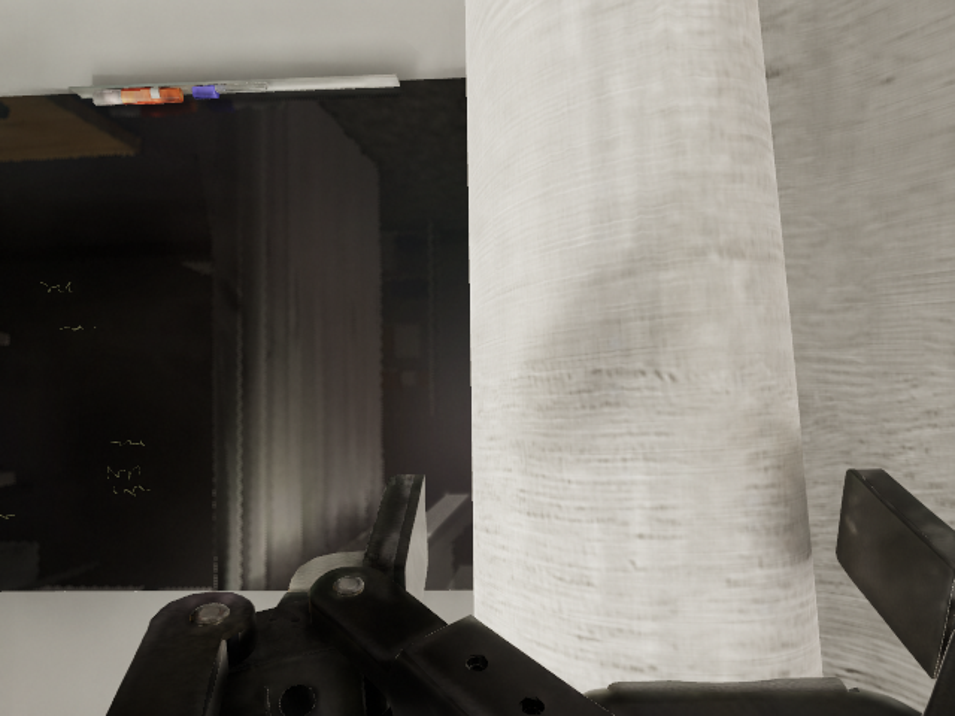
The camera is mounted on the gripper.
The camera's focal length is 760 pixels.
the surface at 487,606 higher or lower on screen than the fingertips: lower
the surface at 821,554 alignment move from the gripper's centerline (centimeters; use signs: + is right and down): [+8.3, +5.8]
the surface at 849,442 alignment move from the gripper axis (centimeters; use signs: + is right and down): [+9.0, +2.0]
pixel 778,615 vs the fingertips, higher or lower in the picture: lower
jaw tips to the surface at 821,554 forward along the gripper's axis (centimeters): 6.9
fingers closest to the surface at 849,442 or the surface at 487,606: surface at 487,606
